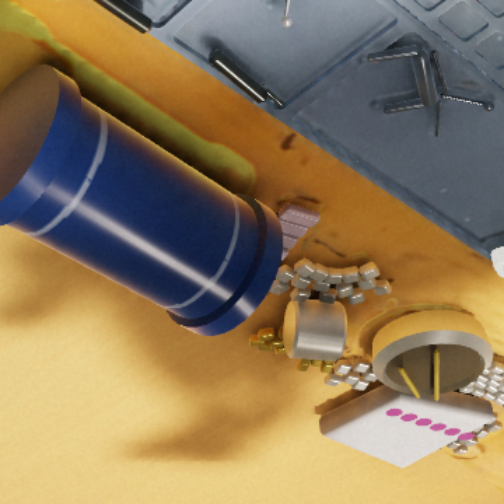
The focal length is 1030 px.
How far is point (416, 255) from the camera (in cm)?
29.9
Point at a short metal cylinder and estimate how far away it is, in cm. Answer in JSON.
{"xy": [318, 332], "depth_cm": 30.3}
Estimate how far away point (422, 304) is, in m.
0.319
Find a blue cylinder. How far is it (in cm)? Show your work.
Pixel: (121, 212)
Edges: (91, 270), (156, 144)
Apparent size = √((156 − 91)² + (270 − 144)²) = 142 px
True size ≈ 3.3 cm
Depth = focal length × true size / apparent size = 1030 × 3.3 / 142 = 23.9 cm
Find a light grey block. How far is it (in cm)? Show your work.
Pixel: (402, 420)
Edges: (319, 418), (474, 434)
Apparent size = √((474 − 319)² + (434 − 418)²) = 156 px
True size ≈ 5.4 cm
Depth = focal length × true size / apparent size = 1030 × 5.4 / 156 = 35.7 cm
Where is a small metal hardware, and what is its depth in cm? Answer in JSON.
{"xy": [427, 95], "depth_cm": 24.0}
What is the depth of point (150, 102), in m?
0.250
